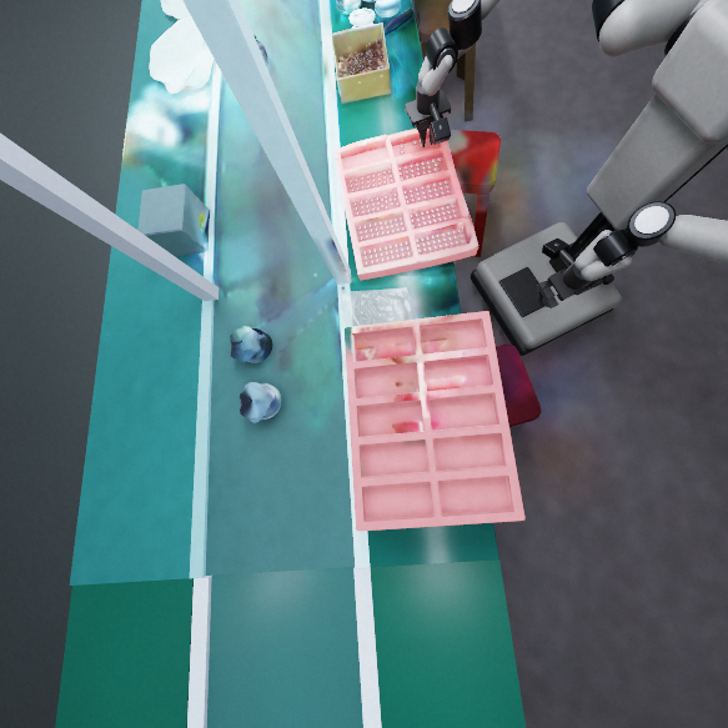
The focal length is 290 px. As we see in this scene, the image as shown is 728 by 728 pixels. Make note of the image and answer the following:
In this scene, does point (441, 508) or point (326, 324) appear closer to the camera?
point (441, 508)

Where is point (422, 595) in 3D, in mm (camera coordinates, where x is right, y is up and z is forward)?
(131, -489, 600)

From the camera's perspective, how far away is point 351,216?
0.795 meters

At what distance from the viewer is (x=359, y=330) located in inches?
25.01

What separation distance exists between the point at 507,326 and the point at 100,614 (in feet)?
5.256

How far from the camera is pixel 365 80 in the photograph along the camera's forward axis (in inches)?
33.99

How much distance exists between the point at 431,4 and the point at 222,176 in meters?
1.462

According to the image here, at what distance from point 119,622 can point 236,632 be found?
277 millimetres

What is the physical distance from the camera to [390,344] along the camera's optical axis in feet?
2.094

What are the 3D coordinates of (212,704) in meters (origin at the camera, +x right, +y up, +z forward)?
(-0.312, -0.723, 0.641)

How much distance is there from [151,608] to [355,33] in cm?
163.4

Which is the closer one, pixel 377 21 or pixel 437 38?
pixel 437 38

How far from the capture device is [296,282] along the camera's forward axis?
82.3 centimetres

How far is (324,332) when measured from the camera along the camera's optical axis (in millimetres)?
777

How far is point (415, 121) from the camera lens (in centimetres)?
71.5

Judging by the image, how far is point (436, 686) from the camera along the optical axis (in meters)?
0.563

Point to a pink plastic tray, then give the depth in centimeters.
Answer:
(433,215), 77.0 centimeters

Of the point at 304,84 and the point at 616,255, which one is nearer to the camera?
the point at 616,255
